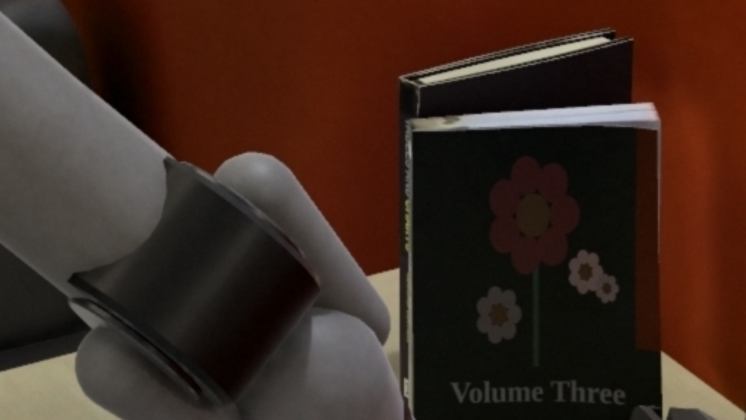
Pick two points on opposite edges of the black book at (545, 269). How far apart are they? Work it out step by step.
Actual span ≈ 14.4 cm
Edges: (408, 269), (659, 269)
Span in the image = 659 − 408 = 251 px
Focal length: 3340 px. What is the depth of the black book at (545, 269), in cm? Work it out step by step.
Distance = focal length × actual span ÷ span in the image = 3340 × 14.4 ÷ 251 = 191.6 cm
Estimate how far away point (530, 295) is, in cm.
193.3
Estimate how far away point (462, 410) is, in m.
1.96
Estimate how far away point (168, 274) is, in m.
1.26
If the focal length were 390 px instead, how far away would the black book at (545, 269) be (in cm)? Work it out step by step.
Distance = focal length × actual span ÷ span in the image = 390 × 14.4 ÷ 251 = 22.4 cm
